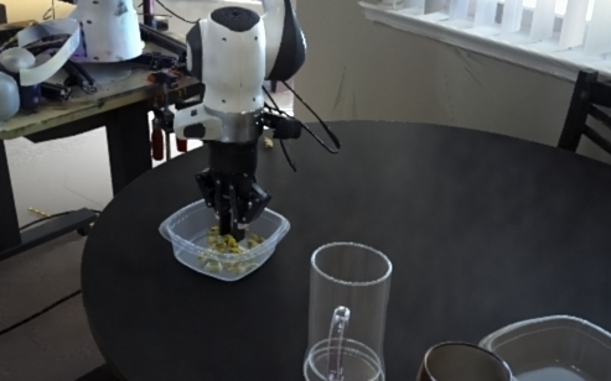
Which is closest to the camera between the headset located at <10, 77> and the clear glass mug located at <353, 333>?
clear glass mug
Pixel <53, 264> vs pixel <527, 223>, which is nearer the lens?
pixel <527, 223>
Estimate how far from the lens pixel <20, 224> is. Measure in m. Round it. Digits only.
2.6
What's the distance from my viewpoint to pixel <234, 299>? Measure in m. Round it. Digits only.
1.0
